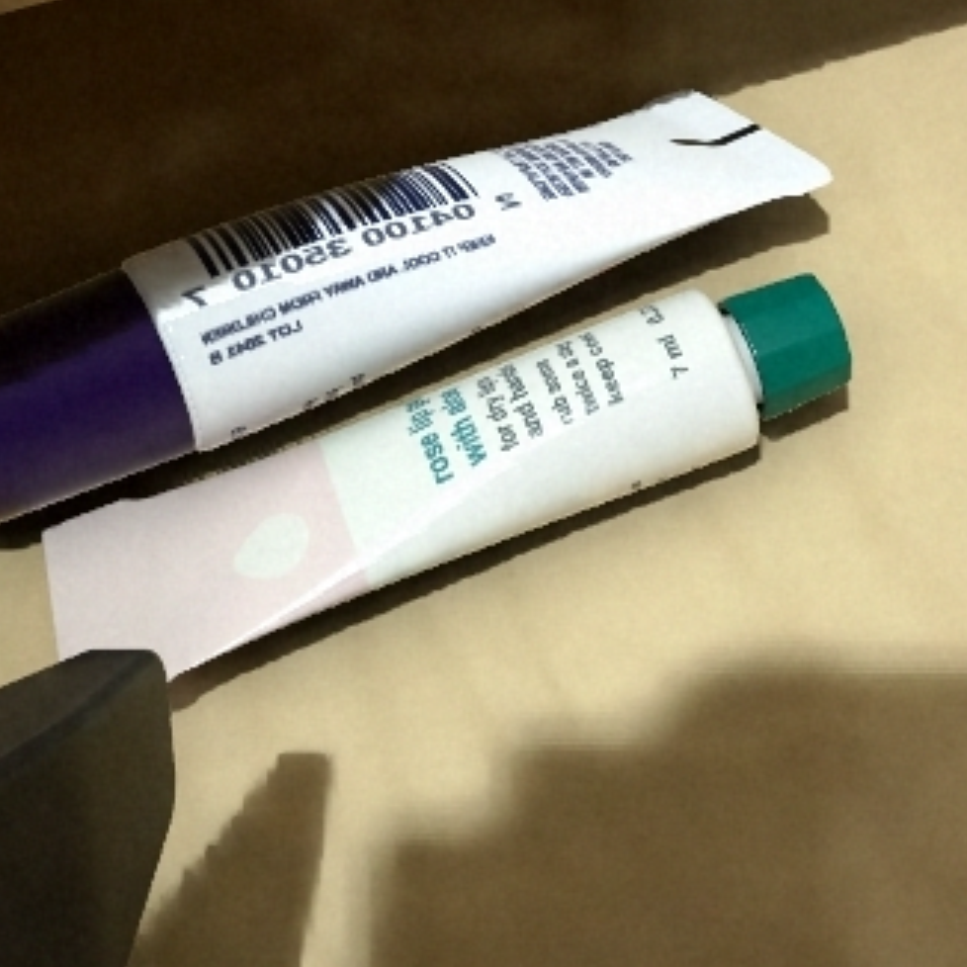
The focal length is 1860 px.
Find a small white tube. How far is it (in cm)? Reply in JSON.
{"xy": [203, 544], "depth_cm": 15.3}
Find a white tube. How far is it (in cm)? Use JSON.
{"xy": [158, 351], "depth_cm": 15.4}
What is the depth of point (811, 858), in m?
0.142
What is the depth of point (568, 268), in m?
0.166
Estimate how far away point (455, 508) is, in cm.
15.0
